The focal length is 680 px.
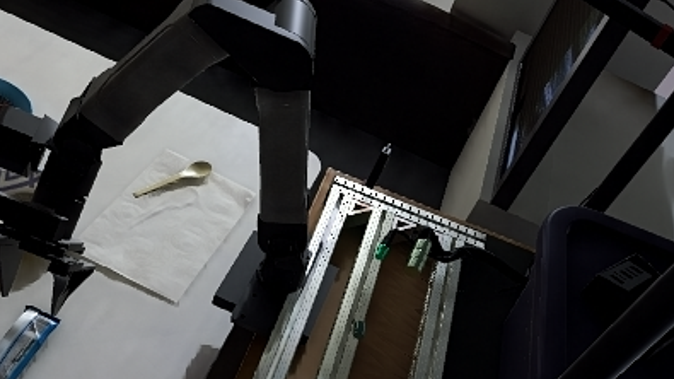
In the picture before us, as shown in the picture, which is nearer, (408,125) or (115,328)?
(115,328)

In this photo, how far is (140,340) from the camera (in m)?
0.93

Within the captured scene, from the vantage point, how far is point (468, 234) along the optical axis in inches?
44.16

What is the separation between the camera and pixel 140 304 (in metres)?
0.97

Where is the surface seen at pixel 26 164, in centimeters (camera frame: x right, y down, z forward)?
(-35.2, -2.6, 78.8)

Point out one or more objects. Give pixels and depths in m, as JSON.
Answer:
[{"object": "white paper towel", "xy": [180, 239], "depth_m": 1.075}, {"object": "snack bar", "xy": [11, 352], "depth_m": 0.846}]

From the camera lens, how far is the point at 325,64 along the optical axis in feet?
5.91

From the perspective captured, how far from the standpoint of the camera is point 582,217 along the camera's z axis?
922 millimetres

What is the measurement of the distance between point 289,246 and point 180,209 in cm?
33.5

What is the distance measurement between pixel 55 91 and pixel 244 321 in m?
0.63

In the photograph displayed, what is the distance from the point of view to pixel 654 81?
178.0 centimetres

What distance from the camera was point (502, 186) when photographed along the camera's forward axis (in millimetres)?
1223

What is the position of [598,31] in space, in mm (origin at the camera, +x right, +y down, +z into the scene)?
(392, -234, 1026)

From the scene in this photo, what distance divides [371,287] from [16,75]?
0.75 meters

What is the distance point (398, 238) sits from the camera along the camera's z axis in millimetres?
1101

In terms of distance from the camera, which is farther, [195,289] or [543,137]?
[543,137]

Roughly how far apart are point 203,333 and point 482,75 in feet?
3.43

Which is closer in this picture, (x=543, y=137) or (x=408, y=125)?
(x=543, y=137)
